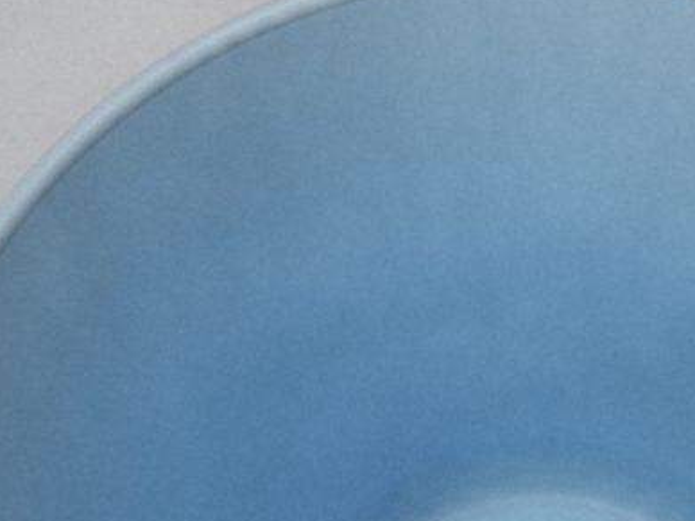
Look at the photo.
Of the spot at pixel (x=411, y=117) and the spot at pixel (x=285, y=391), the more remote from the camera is the spot at pixel (x=285, y=391).
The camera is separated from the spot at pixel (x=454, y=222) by 13 cm.
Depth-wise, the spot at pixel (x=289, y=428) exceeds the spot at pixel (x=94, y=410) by 3 cm.
